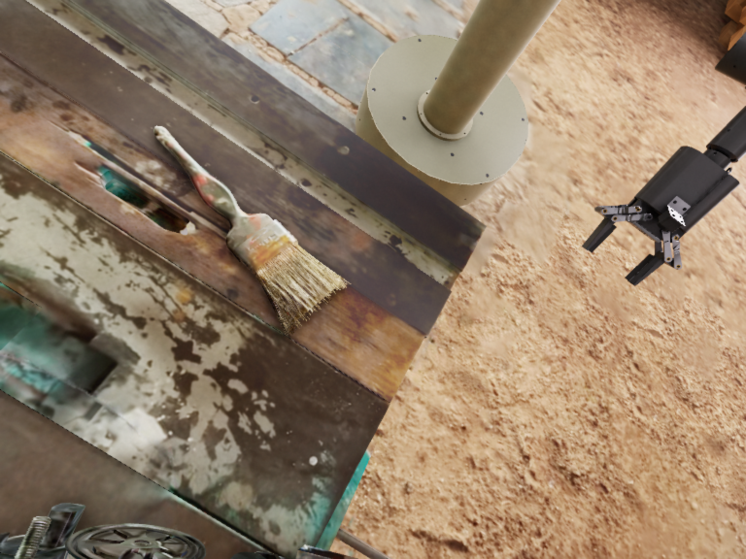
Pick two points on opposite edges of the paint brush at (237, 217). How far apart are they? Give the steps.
Real span ≈ 22.6 cm
Edges: (157, 126), (313, 305)
Apparent span = √((313 − 157)² + (305 − 126)²) = 237 px
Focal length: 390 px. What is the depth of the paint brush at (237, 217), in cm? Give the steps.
Depth = focal length × real span ÷ apparent span = 390 × 22.6 ÷ 237 = 37.2 cm
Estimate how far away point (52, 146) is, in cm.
34.9
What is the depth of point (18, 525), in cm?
27.2
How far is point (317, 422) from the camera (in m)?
0.340
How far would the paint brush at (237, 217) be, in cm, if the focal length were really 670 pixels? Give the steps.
Depth = focal length × real span ÷ apparent span = 670 × 22.6 ÷ 237 = 63.9 cm
